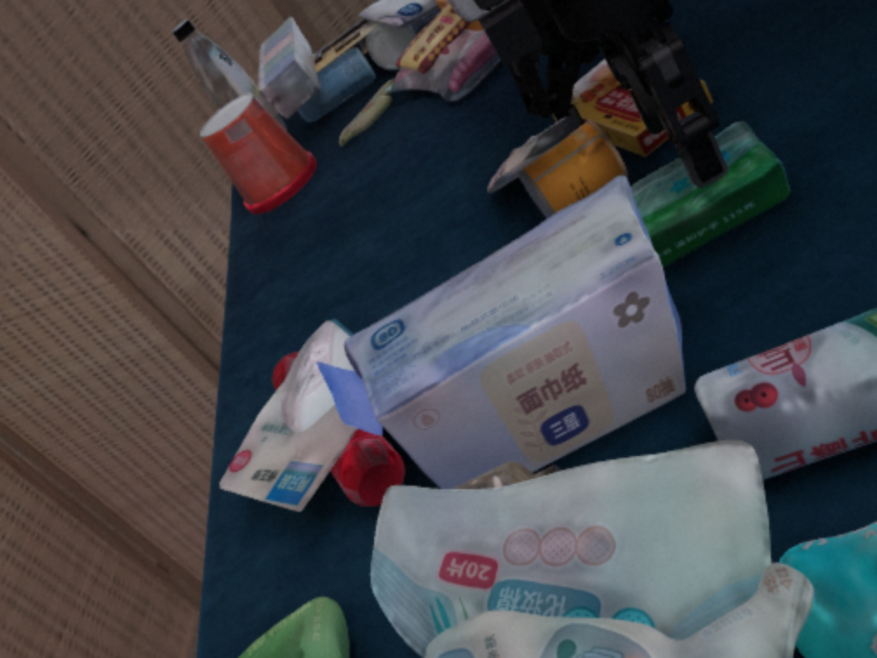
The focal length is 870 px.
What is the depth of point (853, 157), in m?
0.585
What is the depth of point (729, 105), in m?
0.711
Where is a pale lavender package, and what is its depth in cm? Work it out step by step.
Pixel: (595, 364)
Edges: (393, 437), (664, 276)
Span in the image = √((664 − 393)² + (437 − 276)²) = 315 px
Physical span ≈ 17.4 cm
Depth = focal length × physical span ÷ span in the image = 870 × 17.4 ÷ 315 = 48.1 cm
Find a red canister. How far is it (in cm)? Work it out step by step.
Pixel: (254, 138)
Edges: (220, 108), (284, 187)
Span in the image = √((284 − 220)² + (187 − 108)²) = 102 px
Physical span ≈ 13.8 cm
Depth = focal length × physical span ÷ span in the image = 870 × 13.8 ÷ 102 = 117.7 cm
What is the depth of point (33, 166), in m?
1.781
